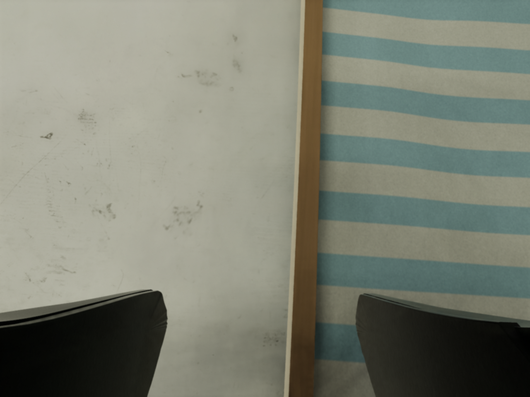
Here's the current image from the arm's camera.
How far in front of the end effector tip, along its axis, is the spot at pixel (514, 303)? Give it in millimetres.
66 mm.
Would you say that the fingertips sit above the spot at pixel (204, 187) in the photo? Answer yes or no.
No.
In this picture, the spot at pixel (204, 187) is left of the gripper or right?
Left.
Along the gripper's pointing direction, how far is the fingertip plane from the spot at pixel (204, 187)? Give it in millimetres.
202 mm.
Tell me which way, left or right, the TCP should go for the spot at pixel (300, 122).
Right.
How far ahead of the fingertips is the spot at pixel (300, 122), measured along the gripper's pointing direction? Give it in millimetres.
121 mm.
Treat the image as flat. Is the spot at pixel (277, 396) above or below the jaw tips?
Below.
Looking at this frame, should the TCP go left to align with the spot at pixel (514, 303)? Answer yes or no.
No.
